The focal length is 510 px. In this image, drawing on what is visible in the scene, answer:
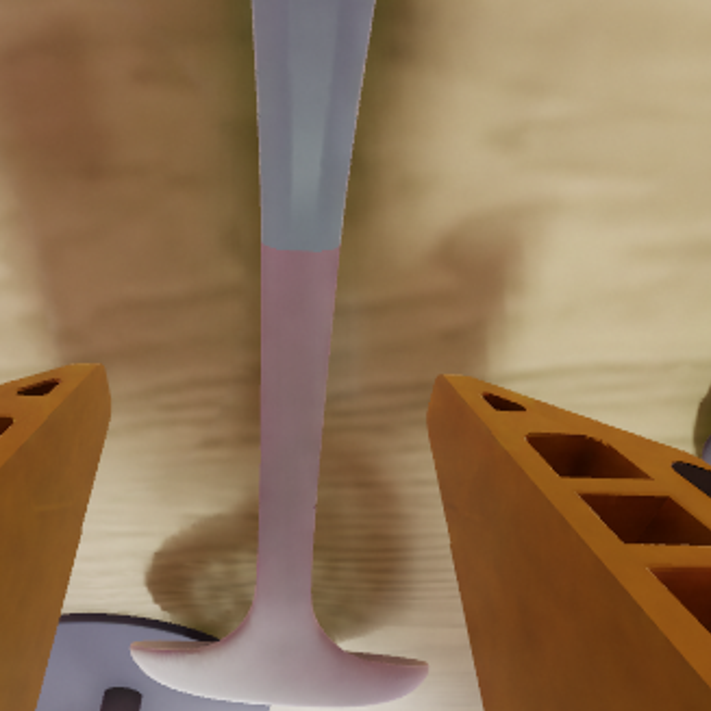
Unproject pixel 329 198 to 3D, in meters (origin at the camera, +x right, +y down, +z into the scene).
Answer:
(-0.006, -0.030, 0.086)

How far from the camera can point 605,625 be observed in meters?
0.061

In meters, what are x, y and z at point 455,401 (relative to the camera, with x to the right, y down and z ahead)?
(0.014, 0.004, 0.093)

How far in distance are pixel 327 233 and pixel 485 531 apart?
52 mm

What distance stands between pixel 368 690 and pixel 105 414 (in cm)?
11.4

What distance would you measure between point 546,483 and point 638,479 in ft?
0.039

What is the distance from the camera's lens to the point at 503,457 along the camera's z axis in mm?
78

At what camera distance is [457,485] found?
96 mm

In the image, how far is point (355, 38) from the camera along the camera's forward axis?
7.1cm

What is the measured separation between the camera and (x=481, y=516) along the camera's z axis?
0.087m

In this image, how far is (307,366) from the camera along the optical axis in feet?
0.347

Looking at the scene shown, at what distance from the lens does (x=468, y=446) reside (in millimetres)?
90

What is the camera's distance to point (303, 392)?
0.358 ft

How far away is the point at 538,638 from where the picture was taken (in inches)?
2.94

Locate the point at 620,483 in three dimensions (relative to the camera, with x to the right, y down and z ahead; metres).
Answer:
(0.029, 0.012, 0.073)
